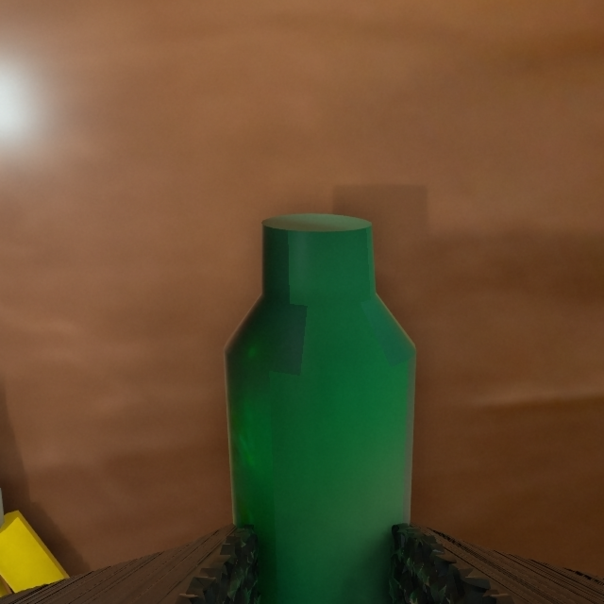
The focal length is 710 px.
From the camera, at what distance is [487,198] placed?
11.8 cm

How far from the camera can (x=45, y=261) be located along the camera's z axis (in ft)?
0.400

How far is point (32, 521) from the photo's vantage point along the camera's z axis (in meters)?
0.139

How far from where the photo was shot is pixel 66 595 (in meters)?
0.059

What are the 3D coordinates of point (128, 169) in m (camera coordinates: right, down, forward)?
(-0.029, -0.022, 0.117)

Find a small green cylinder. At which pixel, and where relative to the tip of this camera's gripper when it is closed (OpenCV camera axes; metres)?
[327, 393], offset (0.000, -0.031, -0.028)

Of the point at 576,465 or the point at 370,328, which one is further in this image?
the point at 576,465

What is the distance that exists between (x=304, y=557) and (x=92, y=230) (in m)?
0.064

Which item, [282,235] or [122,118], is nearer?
[282,235]

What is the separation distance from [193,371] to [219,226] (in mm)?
27

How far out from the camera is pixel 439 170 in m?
0.116

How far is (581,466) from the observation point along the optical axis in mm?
134

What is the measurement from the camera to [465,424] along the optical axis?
0.431ft

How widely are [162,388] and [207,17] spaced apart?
64mm

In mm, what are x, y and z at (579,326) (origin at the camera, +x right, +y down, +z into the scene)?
(49, 4, 125)

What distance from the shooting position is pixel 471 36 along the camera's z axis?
11.0cm

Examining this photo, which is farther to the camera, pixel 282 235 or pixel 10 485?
pixel 10 485

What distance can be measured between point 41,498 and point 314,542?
65 mm
